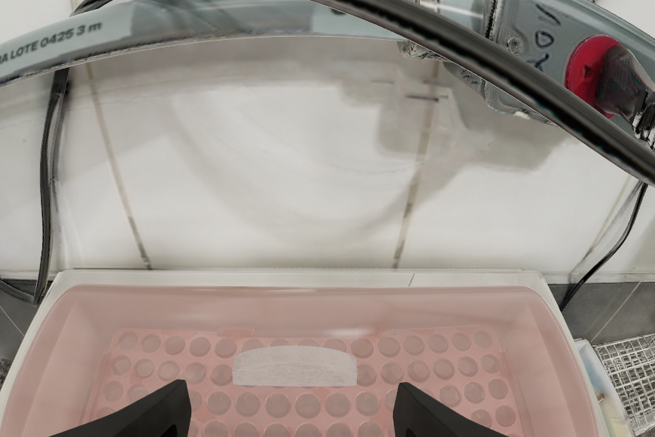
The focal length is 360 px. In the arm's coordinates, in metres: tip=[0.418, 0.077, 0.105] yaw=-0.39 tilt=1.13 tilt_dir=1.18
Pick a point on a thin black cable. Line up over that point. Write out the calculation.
Thin black cable: pixel (572, 293)
Going straight down, the gripper lands at: (292, 415)
Offset right in the image ≈ 0.219 m
Offset up in the image ≈ 0.100 m
Image right, in the arm's axes = (cos(yaw), sin(yaw)) = (cos(-0.39), sin(-0.39)) = (0.925, -0.380)
Image up, in the arm's axes = (-sin(yaw), cos(yaw)) = (0.380, 0.925)
Move = offset right * image right + offset up * image up = 0.219 * (0.925, -0.380) + 0.100 * (0.380, 0.925) = (0.241, 0.009) m
Goal = tip + move = (0.418, 0.077) + (0.241, 0.009) = (0.659, 0.086) m
Distance to move = sqrt(0.241^2 + 0.009^2) = 0.241 m
Lined up before moving (within 0.02 m)? 0.241 >= 0.02, so no
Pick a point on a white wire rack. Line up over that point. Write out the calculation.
White wire rack: pixel (636, 396)
Going straight down, the gripper lands at: (292, 415)
Offset right in the image ≈ 0.355 m
Offset up in the image ≈ 0.029 m
Image right, in the arm's axes = (cos(yaw), sin(yaw)) = (cos(-0.39), sin(-0.39)) = (0.925, -0.380)
Image up, in the arm's axes = (-sin(yaw), cos(yaw)) = (0.380, 0.925)
Move = offset right * image right + offset up * image up = 0.355 * (0.925, -0.380) + 0.029 * (0.380, 0.925) = (0.339, -0.108) m
Goal = tip + move = (0.418, 0.077) + (0.339, -0.108) = (0.757, -0.031) m
Distance to move = sqrt(0.339^2 + (-0.108)^2) = 0.356 m
Lined up before moving (within 0.02 m)? 0.356 >= 0.02, so no
